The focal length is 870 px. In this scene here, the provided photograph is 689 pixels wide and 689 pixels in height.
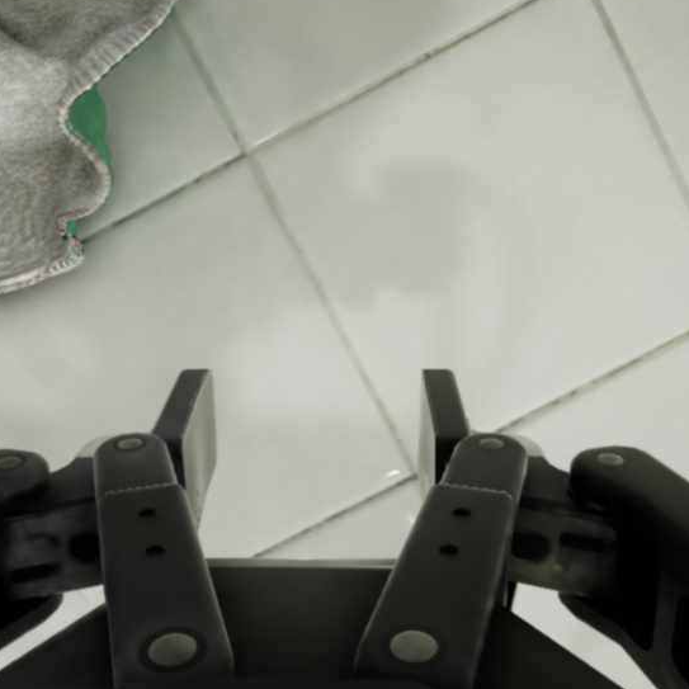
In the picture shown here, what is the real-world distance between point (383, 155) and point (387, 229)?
2.2 cm

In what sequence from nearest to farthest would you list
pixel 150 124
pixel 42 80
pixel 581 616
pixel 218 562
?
pixel 218 562 → pixel 581 616 → pixel 42 80 → pixel 150 124

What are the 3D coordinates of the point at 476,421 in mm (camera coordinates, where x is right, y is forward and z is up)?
(41, 272, -24)

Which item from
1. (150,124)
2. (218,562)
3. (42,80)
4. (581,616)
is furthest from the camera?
(150,124)

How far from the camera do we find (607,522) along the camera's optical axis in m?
0.134

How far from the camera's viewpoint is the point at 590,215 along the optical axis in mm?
265

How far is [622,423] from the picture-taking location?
0.272 meters

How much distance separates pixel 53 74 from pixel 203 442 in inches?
4.41

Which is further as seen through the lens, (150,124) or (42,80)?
(150,124)

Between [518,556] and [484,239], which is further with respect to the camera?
[484,239]

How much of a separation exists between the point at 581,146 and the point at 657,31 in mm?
40

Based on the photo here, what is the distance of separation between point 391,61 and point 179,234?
81mm

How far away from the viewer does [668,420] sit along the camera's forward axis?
27.3 centimetres

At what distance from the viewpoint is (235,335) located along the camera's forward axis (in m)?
0.267

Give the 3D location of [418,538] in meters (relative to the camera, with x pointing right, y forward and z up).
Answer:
(0.009, 0.109, -0.024)

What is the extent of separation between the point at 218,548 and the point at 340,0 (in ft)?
0.560

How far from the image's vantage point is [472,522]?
112 millimetres

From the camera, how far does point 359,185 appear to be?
0.263 m

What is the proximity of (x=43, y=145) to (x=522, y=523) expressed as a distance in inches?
7.14

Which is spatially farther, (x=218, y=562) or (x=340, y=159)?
(x=340, y=159)

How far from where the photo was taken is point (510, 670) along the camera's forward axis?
96 mm

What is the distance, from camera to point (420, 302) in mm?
267

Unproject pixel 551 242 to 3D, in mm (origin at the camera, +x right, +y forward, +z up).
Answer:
(63, 266, 31)
